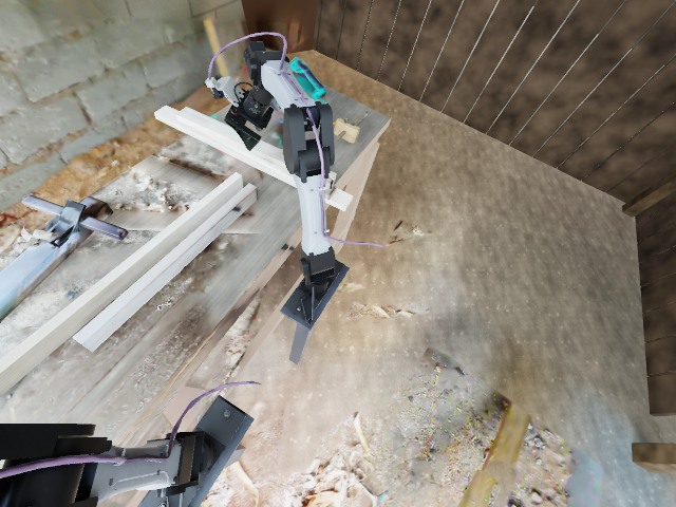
Looking at this photo, what's the depth of the wooden marking gauge at pixel (350,135)?
A) 47.0 in
B) 31.0 in
A
Checking: how far is the pale plank at pixel (97,337) from my camera right now?
A) 42.0 in
B) 107.2 in
C) 67.1 in
D) 26.3 in
D
what depth is the spot at (183,252) at
A) 71.2 in
B) 46.9 in
C) 30.8 in
D) 108.2 in
C
What's the depth to the spot at (185,458)?
A) 5.1 in
B) 38.5 in
C) 10.0 in
D) 19.7 in
D
Check whether the spot at (470,502) lies at a greater depth than the spot at (127,304).
A) Yes
B) No
A
need distance the pale plank at pixel (97,337) to the wooden marking gauge at pixel (350,135)
A) 63.1 in
B) 39.9 in
B
What's the range from the camera to the spot at (59,256)?
A) 15.2 in
B) 7.8 in
C) 29.6 in
D) 4.0 in
C
What is the distance between the camera and the spot at (248,54)?
A) 29.4 in
B) 13.9 in
A
